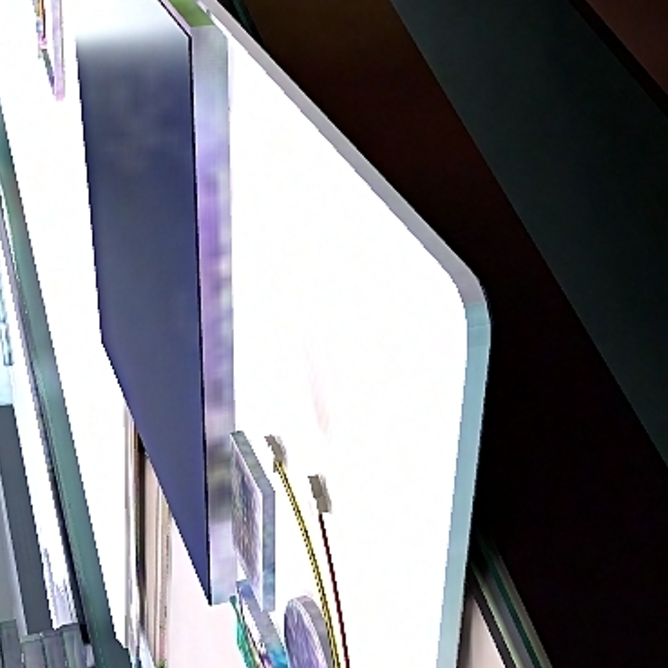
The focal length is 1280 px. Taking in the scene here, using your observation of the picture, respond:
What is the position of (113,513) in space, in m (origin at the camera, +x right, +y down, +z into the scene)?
(-0.096, 0.078, 0.553)

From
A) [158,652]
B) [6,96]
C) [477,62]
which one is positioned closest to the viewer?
[158,652]

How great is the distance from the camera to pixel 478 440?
0.549 feet

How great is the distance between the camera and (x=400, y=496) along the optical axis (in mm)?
197

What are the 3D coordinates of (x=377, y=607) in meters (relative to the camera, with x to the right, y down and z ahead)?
(0.007, 0.046, 0.217)

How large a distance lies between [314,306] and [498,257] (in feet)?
0.108

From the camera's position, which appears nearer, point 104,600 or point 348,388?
point 348,388

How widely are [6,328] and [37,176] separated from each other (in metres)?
0.804

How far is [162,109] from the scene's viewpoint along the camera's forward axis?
0.898ft

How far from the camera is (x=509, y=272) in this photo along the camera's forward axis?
0.220 m

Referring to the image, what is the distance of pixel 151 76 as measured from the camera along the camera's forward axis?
0.278 meters

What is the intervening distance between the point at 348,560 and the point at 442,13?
73.37 inches

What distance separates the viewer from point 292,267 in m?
0.230

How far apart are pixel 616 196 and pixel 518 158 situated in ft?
0.868

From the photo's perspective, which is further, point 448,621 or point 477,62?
point 477,62

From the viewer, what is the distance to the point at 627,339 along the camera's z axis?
161.2 cm

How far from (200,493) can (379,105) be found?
10.9 centimetres

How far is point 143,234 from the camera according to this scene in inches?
12.51

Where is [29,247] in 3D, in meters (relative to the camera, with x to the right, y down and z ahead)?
(-0.249, -0.071, 1.040)

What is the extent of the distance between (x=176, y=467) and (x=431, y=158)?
12.8cm

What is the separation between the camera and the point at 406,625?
20.5cm

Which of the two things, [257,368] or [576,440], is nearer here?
[576,440]

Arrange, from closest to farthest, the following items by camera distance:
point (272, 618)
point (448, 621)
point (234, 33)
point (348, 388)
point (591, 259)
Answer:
point (448, 621)
point (348, 388)
point (234, 33)
point (272, 618)
point (591, 259)
